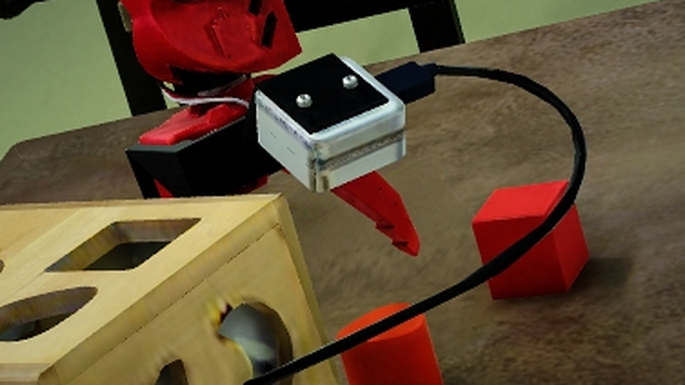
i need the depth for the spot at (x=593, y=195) 1.18m
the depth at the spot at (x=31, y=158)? 1.51m
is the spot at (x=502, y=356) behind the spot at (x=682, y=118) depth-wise no
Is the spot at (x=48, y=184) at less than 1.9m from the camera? yes
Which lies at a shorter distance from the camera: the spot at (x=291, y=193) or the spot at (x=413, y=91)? the spot at (x=413, y=91)
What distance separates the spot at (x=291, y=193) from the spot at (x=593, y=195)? 0.19m
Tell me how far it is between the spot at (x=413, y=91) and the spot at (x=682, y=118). 0.37m
